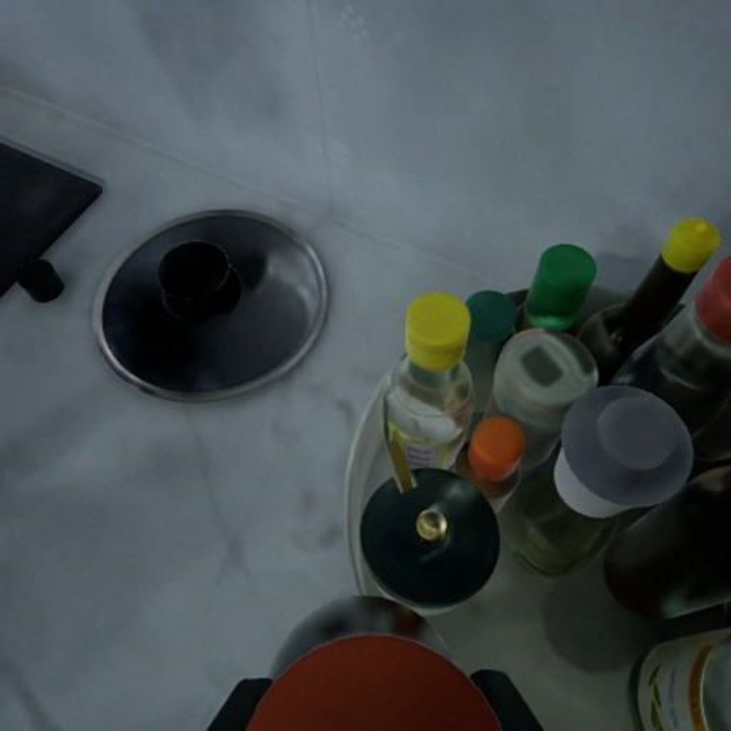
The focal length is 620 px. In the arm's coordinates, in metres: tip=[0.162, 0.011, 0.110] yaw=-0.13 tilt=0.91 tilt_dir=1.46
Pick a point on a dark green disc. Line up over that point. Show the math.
Dark green disc: pixel (421, 526)
Where the gripper would land: (382, 702)
Gap right in the picture ≈ 0.021 m
Gap up in the picture ≈ 0.076 m
Picture right, in the arm's axes = (cos(yaw), sin(yaw)) = (cos(-0.13), sin(-0.13)) = (0.992, -0.130)
Picture up, in the arm's axes = (-sin(yaw), cos(yaw)) = (0.130, 0.992)
Move = gap right × picture right + gap up × picture up = 0.021 × (0.992, -0.130) + 0.076 × (0.130, 0.992) = (0.031, 0.073) m
New position = tip + move = (0.162, 0.011) + (0.031, 0.073) = (0.193, 0.084) m
Distance to move = √(0.031² + 0.073²) = 0.079 m
Lined up before moving (within 0.02 m)? 0.079 ≥ 0.02, so no
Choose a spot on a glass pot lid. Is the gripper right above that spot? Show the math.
Glass pot lid: pixel (164, 301)
Where the gripper would land: (382, 702)
Gap right in the picture ≈ -0.168 m
Gap up in the picture ≈ 0.281 m
Picture right, in the arm's axes = (cos(yaw), sin(yaw)) = (cos(-0.13), sin(-0.13)) = (0.992, -0.130)
Picture up, in the arm's axes = (-sin(yaw), cos(yaw)) = (0.130, 0.992)
Move = gap right × picture right + gap up × picture up = -0.168 × (0.992, -0.130) + 0.281 × (0.130, 0.992) = (-0.130, 0.301) m
New position = tip + move = (0.162, 0.011) + (-0.130, 0.301) = (0.032, 0.312) m
Distance to move = √((-0.130)² + 0.301²) = 0.328 m
Lined up (within 0.02 m)? 0.328 ≥ 0.02, so no
